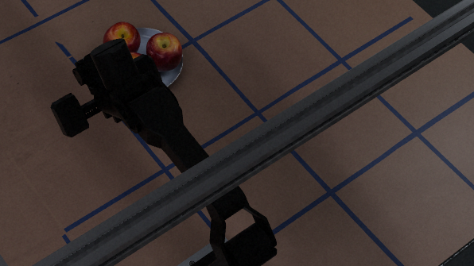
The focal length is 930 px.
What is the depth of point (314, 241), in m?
1.794
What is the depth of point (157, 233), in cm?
84.4
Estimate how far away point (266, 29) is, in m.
2.107
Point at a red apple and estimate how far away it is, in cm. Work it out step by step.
Location: (165, 58)
Endpoints: (164, 32), (164, 71)
Span in pixels = 71 - 32 = 39 px
True span ≈ 8.3 cm
Distance from the camera = focal length * true span / span in pixels = 930 * 8.3 / 39 = 197.9 cm
